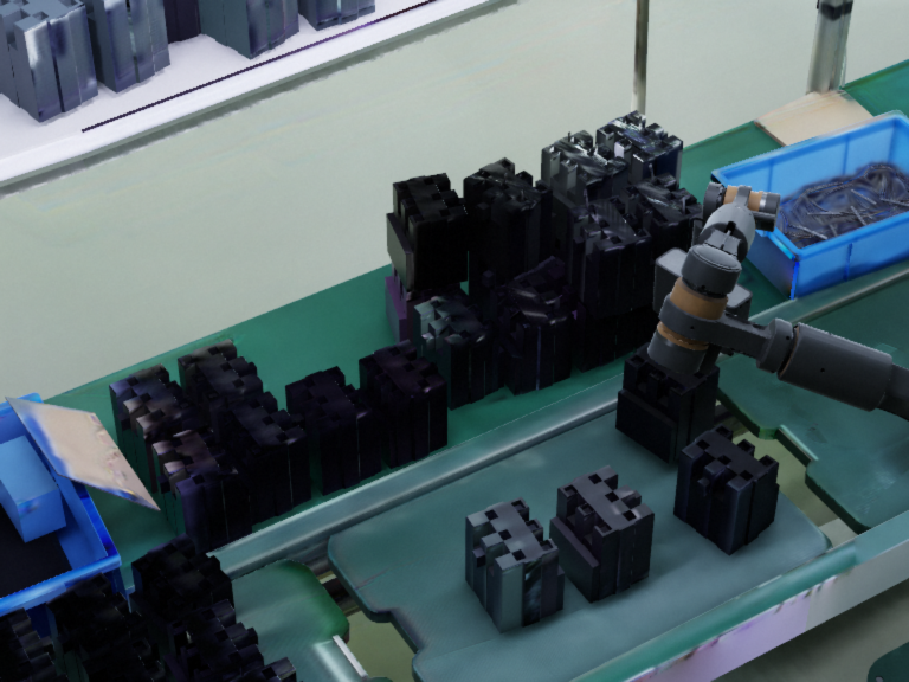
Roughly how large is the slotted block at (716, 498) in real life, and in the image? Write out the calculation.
Actual span ≈ 14.3 cm
Edges: (695, 529), (754, 448)
Span in the image = √((754 − 695)² + (529 − 448)²) = 100 px
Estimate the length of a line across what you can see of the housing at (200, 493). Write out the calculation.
Actual span ≈ 16.7 cm
Edges: (175, 434), (223, 546)
Span in the image = √((223 − 175)² + (546 − 434)²) = 122 px
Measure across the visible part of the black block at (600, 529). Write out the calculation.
Actual span ≈ 16.7 cm
Edges: (572, 479), (632, 584)
Span in the image = √((632 − 572)² + (584 − 479)²) = 121 px
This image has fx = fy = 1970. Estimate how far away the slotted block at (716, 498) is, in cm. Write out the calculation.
Depth = focal length × actual span ÷ span in the image = 1970 × 14.3 ÷ 100 = 281.7 cm
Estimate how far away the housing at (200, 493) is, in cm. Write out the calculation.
Depth = focal length × actual span ÷ span in the image = 1970 × 16.7 ÷ 122 = 269.7 cm
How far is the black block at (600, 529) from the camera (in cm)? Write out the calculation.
Depth = focal length × actual span ÷ span in the image = 1970 × 16.7 ÷ 121 = 271.9 cm
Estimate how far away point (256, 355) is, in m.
2.977
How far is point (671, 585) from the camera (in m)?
2.644
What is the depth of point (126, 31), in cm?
228.0
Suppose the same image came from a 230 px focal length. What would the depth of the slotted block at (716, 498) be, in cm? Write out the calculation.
Depth = focal length × actual span ÷ span in the image = 230 × 14.3 ÷ 100 = 32.9 cm
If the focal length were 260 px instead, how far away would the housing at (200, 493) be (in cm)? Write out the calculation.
Depth = focal length × actual span ÷ span in the image = 260 × 16.7 ÷ 122 = 35.6 cm
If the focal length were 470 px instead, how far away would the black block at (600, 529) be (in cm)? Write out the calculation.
Depth = focal length × actual span ÷ span in the image = 470 × 16.7 ÷ 121 = 64.9 cm
